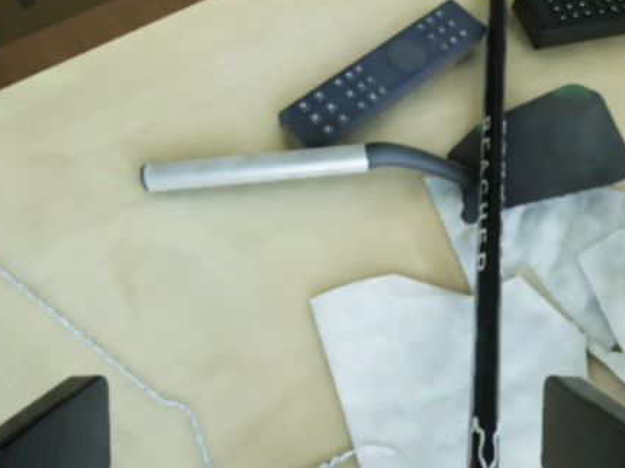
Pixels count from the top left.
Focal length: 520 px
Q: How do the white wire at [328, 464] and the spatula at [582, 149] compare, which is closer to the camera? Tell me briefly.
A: That would be the white wire.
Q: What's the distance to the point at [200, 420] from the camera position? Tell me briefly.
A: Maybe 32.2 cm.
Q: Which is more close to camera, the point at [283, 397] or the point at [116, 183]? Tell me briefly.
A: The point at [283, 397] is the nearer one.
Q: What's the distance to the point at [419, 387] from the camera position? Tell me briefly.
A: The point at [419, 387] sits about 33.1 cm away.
